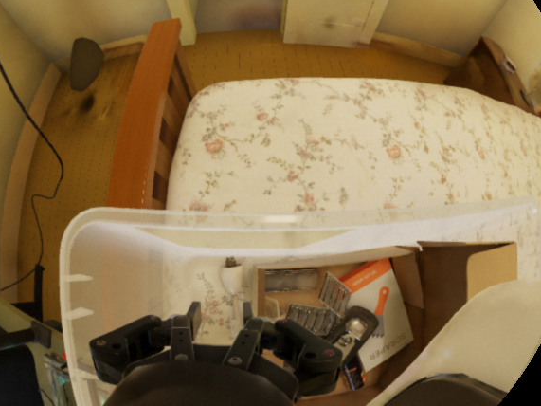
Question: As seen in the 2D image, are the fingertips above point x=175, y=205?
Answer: no

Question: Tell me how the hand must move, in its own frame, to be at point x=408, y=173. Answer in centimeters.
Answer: right 36.1 cm / up 15.5 cm / forward 19.3 cm

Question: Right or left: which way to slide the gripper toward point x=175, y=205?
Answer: left

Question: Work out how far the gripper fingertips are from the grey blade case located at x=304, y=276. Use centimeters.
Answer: about 20.7 cm

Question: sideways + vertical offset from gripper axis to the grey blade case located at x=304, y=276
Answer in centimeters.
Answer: right 12.0 cm / down 1.8 cm

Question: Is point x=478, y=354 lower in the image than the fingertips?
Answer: yes

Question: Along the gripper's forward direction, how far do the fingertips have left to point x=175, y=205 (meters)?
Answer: about 0.220 m

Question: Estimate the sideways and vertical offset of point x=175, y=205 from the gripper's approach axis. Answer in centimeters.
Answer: left 9.9 cm / up 9.9 cm

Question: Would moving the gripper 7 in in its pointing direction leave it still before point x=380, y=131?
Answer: yes

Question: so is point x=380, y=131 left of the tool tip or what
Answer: no

